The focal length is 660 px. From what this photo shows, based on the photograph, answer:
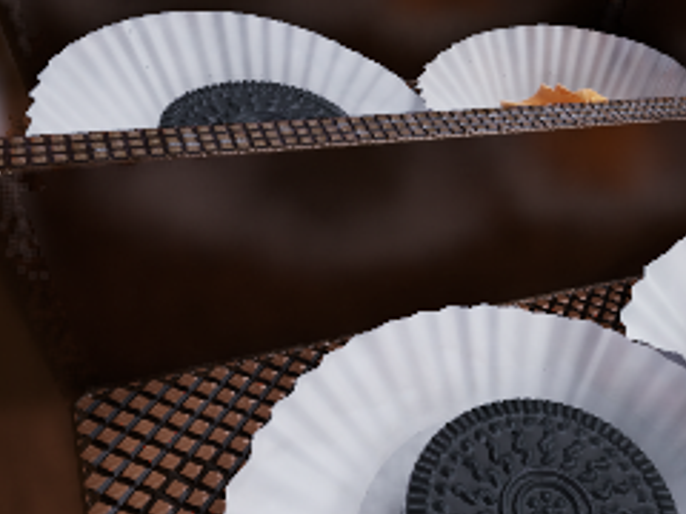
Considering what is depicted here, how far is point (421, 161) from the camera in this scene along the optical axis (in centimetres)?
12.3

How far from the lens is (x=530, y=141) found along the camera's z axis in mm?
127

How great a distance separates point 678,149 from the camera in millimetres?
140

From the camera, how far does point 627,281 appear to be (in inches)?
6.40

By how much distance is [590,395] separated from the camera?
0.125 m

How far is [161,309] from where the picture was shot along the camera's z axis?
0.128 metres

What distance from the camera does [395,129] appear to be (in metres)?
0.122
